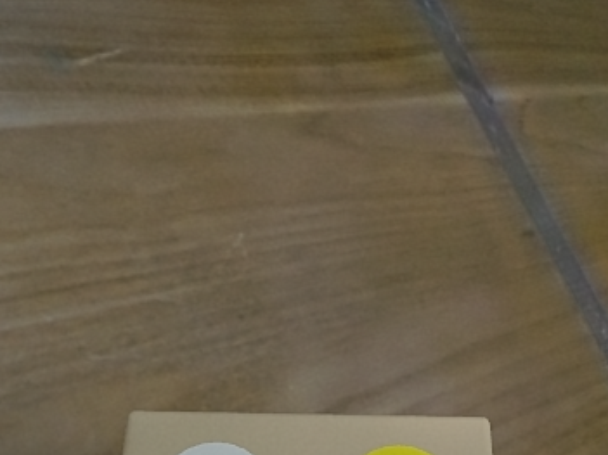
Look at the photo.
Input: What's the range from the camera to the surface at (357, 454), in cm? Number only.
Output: 16.1
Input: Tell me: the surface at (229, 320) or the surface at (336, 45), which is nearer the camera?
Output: surface at (229, 320)
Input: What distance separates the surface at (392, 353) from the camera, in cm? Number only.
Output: 40.1
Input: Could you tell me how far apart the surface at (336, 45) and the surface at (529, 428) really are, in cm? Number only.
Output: 16.2
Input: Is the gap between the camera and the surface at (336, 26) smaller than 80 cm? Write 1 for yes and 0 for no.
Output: 1
